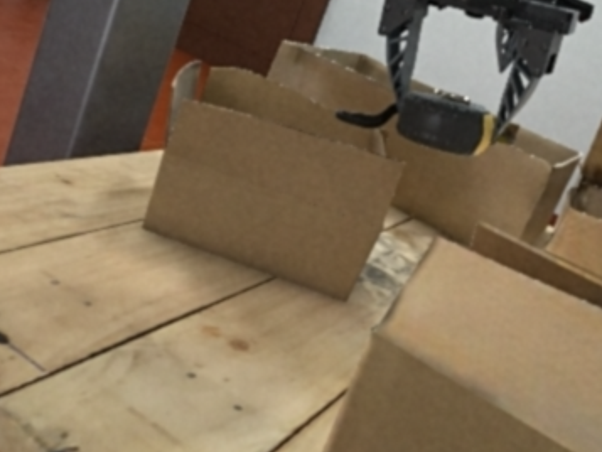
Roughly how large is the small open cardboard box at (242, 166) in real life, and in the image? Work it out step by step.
True size: about 17.7 cm
Edge pixels: (165, 139), (384, 218)
Size in the image = sqrt((384 - 165)^2 + (218 - 139)^2) = 233 px
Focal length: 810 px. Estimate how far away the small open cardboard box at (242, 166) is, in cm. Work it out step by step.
Distance = focal length * true size / size in the image = 810 * 17.7 / 233 = 61.5 cm
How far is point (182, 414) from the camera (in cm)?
42.8
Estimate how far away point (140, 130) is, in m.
0.96
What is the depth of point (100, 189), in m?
0.67
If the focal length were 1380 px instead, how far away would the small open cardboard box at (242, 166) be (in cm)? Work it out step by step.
Distance = focal length * true size / size in the image = 1380 * 17.7 / 233 = 104.8 cm
